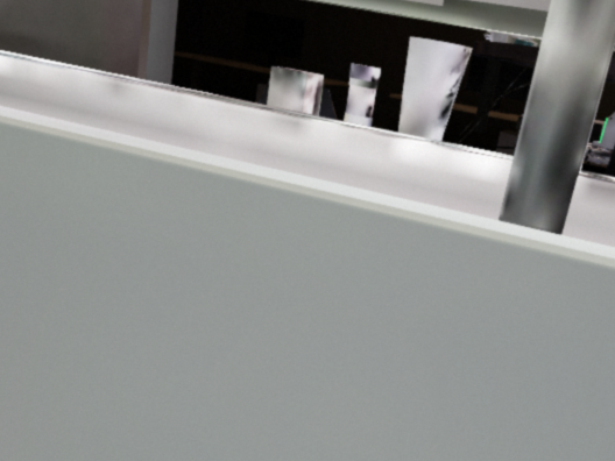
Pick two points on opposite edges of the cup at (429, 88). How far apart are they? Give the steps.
Actual span ≈ 6.2 cm
Edge pixels: (404, 83), (456, 94)
Apparent span = √((456 − 404)² + (94 − 83)²) = 53 px
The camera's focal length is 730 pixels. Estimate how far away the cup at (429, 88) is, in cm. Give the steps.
Distance = focal length × actual span / apparent span = 730 × 6.2 / 53 = 85.4 cm
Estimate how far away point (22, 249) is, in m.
0.766
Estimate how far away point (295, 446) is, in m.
0.721
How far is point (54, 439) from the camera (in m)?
0.824
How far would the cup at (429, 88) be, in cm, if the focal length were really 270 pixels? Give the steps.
Distance = focal length × actual span / apparent span = 270 × 6.2 / 53 = 31.6 cm
